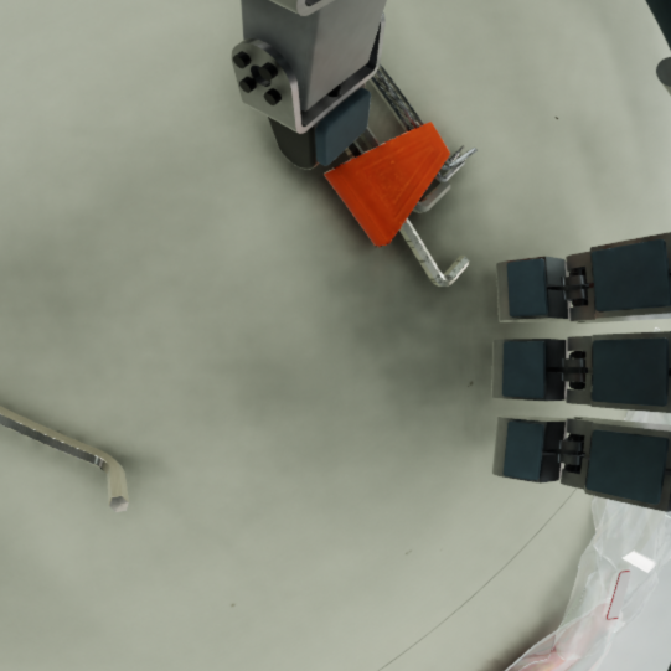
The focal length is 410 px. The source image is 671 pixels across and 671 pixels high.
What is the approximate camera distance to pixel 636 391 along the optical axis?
0.109 meters

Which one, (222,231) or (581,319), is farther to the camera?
(581,319)

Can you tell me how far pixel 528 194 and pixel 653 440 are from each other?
0.416 feet

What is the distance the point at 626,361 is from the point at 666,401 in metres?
0.020

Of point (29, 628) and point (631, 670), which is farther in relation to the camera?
point (631, 670)

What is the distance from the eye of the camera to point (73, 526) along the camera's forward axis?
107 mm

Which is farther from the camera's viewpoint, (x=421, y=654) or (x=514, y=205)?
(x=421, y=654)

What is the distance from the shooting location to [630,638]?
0.499 metres

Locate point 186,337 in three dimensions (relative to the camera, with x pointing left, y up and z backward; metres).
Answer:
(0.045, 0.000, -0.118)

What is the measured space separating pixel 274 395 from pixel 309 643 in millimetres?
140

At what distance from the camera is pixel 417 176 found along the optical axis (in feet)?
0.441

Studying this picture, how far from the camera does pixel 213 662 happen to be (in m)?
0.142

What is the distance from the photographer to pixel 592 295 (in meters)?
0.133

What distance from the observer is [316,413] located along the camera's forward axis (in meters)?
0.143

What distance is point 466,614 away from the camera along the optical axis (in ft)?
0.746

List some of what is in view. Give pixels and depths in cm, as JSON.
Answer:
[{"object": "clear plastic bag", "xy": [650, 541], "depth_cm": 25.8}, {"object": "orange hex key holder", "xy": [411, 169], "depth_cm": 13.3}]

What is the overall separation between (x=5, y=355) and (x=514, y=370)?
177mm

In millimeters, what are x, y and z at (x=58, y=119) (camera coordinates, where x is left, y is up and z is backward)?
(79, 63, -87)
